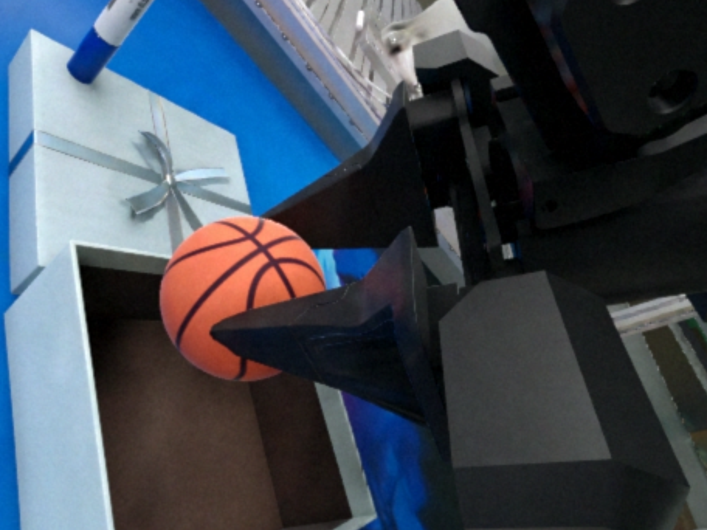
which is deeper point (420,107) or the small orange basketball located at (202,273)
Point (420,107) is deeper.
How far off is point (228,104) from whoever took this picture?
Point (228,104) sits about 445 millimetres away.
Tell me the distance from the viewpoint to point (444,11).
Maybe 700 millimetres.
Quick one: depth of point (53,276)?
171 millimetres or so.
